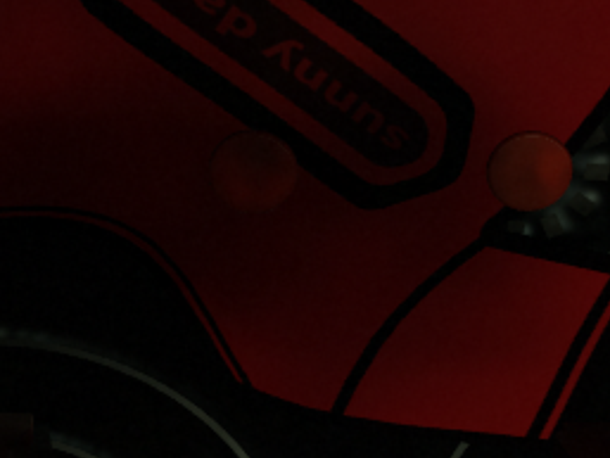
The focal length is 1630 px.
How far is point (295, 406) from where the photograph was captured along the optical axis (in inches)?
9.07

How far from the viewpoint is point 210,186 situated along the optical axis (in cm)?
21.6

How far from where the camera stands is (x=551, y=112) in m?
0.21

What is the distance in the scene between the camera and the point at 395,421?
9.12 inches

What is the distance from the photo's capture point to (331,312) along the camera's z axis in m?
0.22

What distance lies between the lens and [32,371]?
0.23 metres

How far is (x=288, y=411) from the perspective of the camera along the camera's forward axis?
0.757ft

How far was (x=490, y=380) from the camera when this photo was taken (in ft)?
0.75

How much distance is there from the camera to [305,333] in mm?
226

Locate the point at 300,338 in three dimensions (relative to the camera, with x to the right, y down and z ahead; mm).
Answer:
(-1, 15, 226)

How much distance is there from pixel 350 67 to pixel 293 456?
0.06 m

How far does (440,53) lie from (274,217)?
0.103 feet

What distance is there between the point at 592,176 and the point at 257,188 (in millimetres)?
45

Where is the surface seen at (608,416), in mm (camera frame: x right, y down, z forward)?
(43, 26, 234)

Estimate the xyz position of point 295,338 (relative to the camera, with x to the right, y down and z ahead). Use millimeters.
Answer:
(-1, 15, 226)
